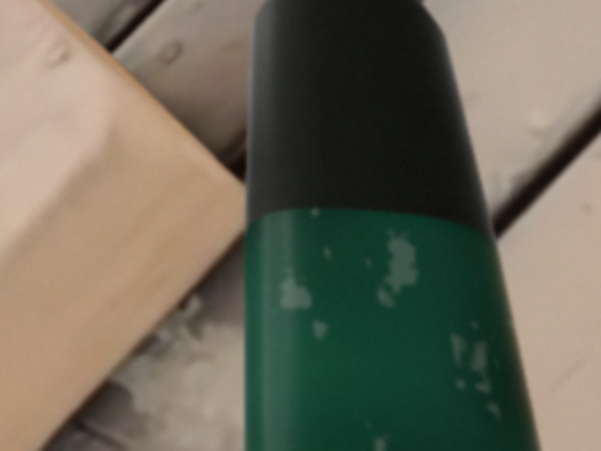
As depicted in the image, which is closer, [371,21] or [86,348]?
[371,21]

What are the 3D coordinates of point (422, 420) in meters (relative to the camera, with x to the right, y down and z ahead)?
(0.020, 0.032, 0.135)

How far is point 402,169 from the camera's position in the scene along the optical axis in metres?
0.159

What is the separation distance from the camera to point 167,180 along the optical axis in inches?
8.25

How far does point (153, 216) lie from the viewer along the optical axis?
0.215 meters

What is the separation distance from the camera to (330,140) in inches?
6.48

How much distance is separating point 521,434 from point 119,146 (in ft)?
0.356

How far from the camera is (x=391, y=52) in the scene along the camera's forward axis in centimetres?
17.6

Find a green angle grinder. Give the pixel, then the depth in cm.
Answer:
(335,353), 14.2 cm

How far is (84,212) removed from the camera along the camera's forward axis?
197mm

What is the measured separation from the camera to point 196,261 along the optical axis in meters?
0.240

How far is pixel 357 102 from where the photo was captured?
0.169 metres

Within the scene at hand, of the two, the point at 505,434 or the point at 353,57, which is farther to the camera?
the point at 353,57

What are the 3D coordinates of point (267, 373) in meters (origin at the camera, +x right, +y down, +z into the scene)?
(-0.006, 0.026, 0.147)

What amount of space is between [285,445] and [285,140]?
61mm

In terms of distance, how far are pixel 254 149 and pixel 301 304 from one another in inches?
1.61

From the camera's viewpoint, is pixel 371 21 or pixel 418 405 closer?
pixel 418 405

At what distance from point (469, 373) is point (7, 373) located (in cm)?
12.8
